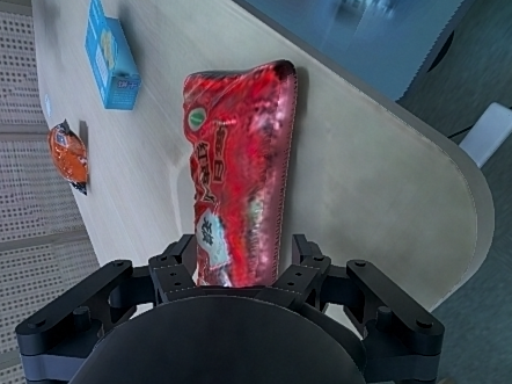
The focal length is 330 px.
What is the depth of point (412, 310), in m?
0.12
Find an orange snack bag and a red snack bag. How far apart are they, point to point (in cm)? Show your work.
Orange snack bag: at (75, 162), depth ≈ 75.4 cm
Red snack bag: at (257, 139), depth ≈ 22.6 cm
Difference across the image ≈ 42.0 cm
Depth difference = 75.4 − 22.6 = 52.8 cm
Straight-line distance = √(difference across the image² + depth difference²) = √(42.0² + 52.8²) = 67.5 cm
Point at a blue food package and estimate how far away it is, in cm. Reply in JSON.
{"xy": [118, 66], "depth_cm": 43.9}
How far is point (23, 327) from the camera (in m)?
0.10
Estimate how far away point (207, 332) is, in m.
0.06
